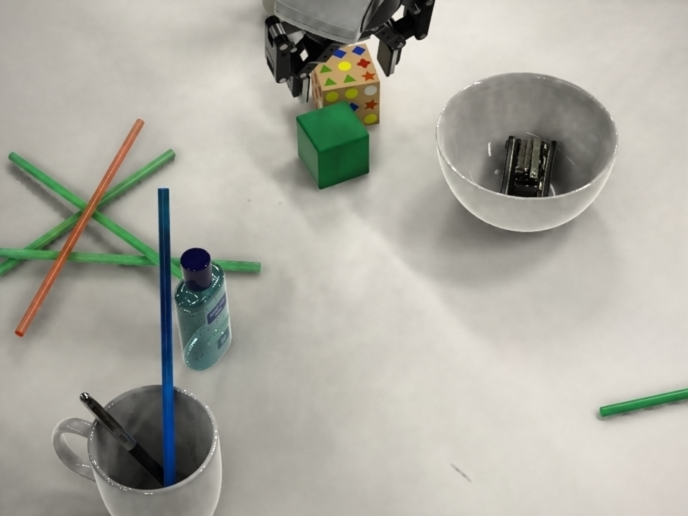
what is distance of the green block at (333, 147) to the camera 1.261 metres
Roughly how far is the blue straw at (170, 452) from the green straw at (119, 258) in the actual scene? 0.247 metres
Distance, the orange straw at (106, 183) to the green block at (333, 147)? 0.201 metres
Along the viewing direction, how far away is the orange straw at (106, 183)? 1.270 metres
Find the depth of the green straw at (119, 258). 1.230 metres
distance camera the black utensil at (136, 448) 1.030 metres
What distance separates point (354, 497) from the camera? 1.090 metres
